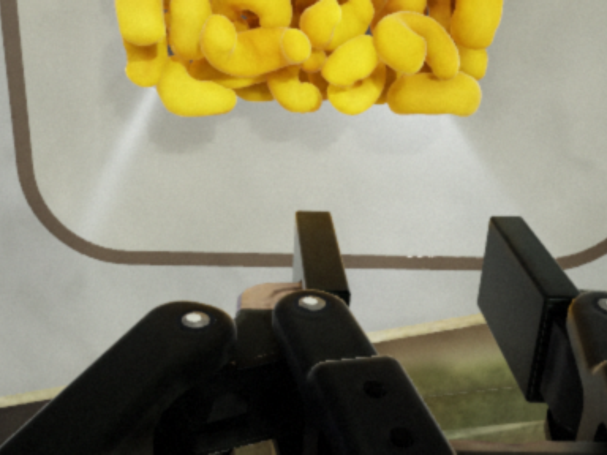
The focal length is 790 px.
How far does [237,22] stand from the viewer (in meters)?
0.297

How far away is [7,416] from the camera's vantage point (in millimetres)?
1302

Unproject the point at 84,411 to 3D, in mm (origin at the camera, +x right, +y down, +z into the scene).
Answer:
(-27, 23, 97)

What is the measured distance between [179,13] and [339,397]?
21.3 centimetres

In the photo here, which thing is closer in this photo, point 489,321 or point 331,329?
point 331,329

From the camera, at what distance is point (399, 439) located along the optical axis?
8.8 cm

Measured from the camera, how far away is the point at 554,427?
135 millimetres

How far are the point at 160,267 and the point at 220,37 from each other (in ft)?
0.440

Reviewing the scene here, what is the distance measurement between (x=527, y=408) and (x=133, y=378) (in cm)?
134.2

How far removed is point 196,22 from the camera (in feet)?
0.920

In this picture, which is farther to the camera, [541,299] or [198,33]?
[198,33]

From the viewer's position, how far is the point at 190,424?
0.390ft

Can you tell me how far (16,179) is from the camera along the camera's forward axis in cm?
34.7

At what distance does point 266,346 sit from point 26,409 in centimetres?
129.4

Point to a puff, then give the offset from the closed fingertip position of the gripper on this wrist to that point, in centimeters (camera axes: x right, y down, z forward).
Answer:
[290,46], offset (-2.7, -6.9, 10.4)

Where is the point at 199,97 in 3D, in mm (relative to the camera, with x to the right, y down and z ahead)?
(-39, -49, 293)

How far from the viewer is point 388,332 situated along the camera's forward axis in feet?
1.280

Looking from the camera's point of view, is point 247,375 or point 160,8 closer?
point 247,375
